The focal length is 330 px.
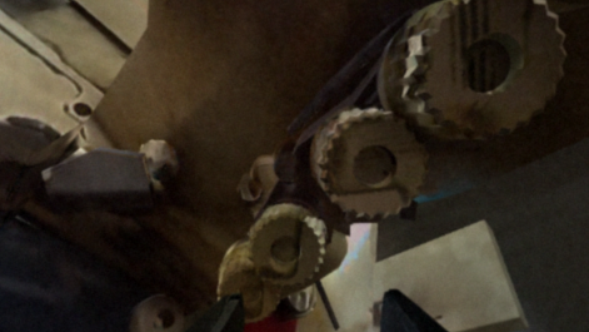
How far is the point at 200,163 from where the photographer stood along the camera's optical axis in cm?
17.5

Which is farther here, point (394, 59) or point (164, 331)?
point (164, 331)

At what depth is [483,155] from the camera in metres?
0.12

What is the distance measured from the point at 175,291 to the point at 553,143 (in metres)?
0.25

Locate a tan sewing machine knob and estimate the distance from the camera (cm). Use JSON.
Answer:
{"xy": [286, 229], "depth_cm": 10.6}

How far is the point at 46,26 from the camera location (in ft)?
0.63

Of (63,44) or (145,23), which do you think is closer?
(63,44)

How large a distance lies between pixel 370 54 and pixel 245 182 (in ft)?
0.30

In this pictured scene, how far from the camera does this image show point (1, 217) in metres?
0.21

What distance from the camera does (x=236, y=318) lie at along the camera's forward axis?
0.09 m

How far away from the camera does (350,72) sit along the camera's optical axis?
102 mm

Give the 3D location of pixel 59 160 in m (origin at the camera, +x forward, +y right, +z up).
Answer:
(0.194, -0.133, 0.003)

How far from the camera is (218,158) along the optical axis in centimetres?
17.0

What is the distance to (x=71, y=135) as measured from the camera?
184 mm

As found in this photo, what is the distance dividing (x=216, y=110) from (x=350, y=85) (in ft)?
0.21

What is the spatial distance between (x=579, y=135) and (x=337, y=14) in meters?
0.09

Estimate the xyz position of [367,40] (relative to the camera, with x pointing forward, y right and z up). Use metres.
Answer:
(0.108, 0.024, 0.041)
